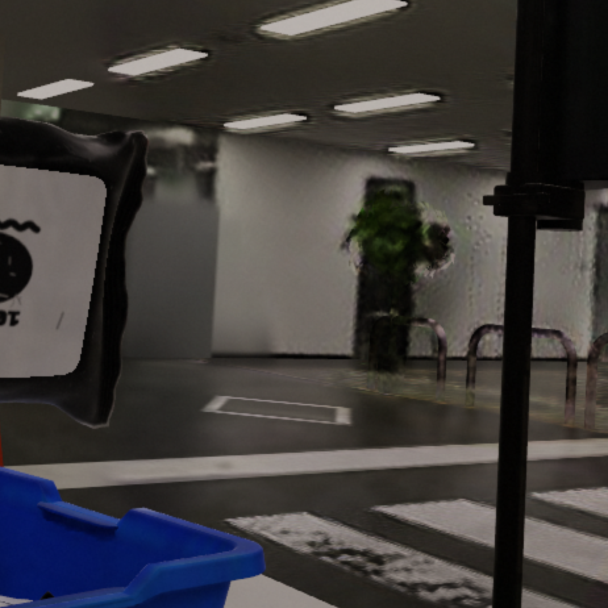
The camera sees the spot at (38, 179) at a depth of 0.29 meters.
From where the picture was taken, the spot at (509, 421) is about 2.05 meters away.
The distance between the lens and the spot at (101, 248) is 0.31 meters.
In camera coordinates, the spot at (132, 596) has a depth of 0.48 meters.
Of the spot at (175, 520) and the spot at (519, 186), the more remote from the camera is the spot at (519, 186).
